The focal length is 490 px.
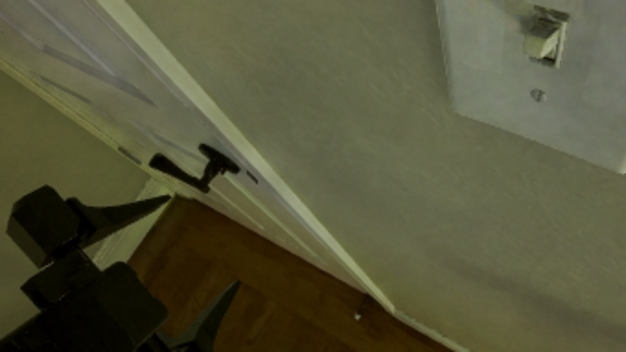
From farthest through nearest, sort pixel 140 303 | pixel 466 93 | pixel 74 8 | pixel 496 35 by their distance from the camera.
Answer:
1. pixel 74 8
2. pixel 140 303
3. pixel 466 93
4. pixel 496 35

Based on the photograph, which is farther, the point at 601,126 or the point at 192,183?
the point at 192,183

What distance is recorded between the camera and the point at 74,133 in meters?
1.49

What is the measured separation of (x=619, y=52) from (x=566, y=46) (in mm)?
17

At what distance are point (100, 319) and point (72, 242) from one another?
9.1cm

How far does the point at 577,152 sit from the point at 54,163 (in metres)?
1.52

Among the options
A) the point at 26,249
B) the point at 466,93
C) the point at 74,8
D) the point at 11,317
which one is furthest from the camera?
the point at 11,317

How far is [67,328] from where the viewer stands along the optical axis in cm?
30.4

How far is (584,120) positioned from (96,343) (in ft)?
0.93

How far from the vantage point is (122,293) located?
29.6cm

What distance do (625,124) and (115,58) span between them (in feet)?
1.64

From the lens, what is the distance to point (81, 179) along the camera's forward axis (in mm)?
1557

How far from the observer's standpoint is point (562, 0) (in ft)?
0.46

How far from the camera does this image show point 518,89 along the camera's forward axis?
18.4 centimetres

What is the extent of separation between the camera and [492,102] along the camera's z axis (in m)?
0.20

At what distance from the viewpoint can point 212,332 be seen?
381 millimetres

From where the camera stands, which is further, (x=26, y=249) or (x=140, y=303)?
(x=26, y=249)

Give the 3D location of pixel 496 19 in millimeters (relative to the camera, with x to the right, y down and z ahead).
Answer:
(61, -51, 161)

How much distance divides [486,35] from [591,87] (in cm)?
3.9

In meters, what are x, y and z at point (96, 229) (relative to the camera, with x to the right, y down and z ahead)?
(-0.145, 0.037, 0.352)

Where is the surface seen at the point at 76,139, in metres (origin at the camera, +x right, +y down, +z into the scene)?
(-0.664, -0.100, 1.496)

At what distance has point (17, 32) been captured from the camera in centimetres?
74.5
